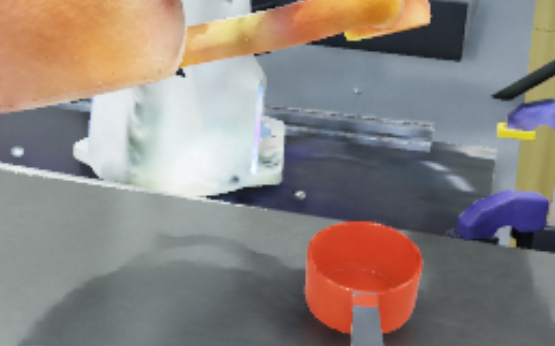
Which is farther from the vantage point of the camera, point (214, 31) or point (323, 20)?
point (214, 31)

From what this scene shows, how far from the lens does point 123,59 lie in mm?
295

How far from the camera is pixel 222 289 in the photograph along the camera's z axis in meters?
0.680

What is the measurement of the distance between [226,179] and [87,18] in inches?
27.10

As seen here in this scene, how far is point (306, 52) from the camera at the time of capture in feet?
4.892

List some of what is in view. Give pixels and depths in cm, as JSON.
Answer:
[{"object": "red measuring cup", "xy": [358, 269], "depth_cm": 67.9}]

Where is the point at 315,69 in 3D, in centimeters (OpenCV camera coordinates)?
(4.5, -12.3, 142.2)

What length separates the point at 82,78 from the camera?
0.292 metres

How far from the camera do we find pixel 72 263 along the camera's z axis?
0.698 m

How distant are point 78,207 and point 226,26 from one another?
1.539 feet

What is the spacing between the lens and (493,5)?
71.03 inches

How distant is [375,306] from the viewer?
609mm

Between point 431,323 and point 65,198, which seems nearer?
point 431,323

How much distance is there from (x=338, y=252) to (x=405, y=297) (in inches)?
2.31

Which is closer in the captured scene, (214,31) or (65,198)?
(214,31)

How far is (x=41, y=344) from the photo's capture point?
0.603m

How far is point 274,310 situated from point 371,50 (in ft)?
2.934

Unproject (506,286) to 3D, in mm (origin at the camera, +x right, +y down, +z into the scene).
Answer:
(135, 67, 710)
